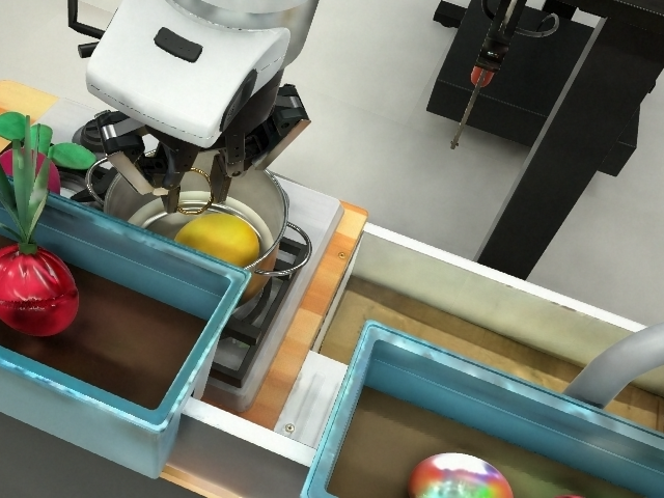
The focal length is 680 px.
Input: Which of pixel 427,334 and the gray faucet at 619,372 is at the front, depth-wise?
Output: Comparing pixel 427,334 and the gray faucet at 619,372, the smaller distance from the camera belongs to the gray faucet at 619,372.
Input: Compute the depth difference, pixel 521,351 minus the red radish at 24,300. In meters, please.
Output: Taking the red radish at 24,300 as the reference, pixel 521,351 is farther away by 0.332 meters.
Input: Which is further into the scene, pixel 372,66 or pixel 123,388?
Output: From the camera's viewpoint, the farther of pixel 372,66 and pixel 123,388 is pixel 372,66.
